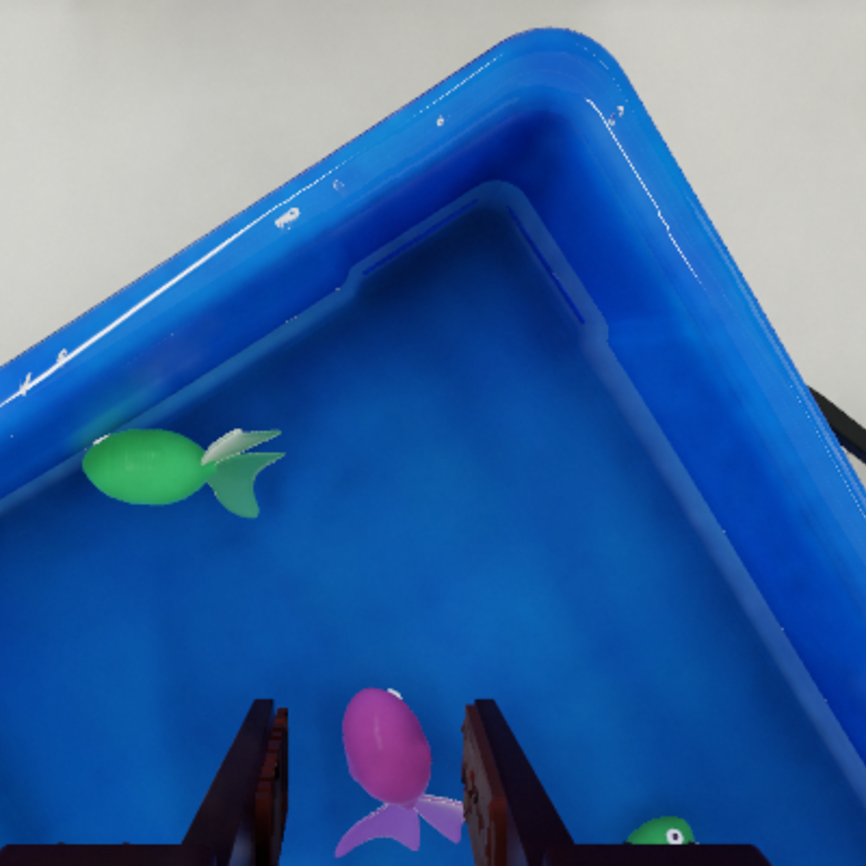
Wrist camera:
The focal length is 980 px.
gripper translation to the surface at x=570, y=650 - Right 0.046m; up 0.010m; forward 0.036m.
pre-approach end effector alignment for the surface at x=148, y=234 - Left 0.051m; up 0.106m.
axial distance tip to the surface at x=148, y=234 - 0.038m.
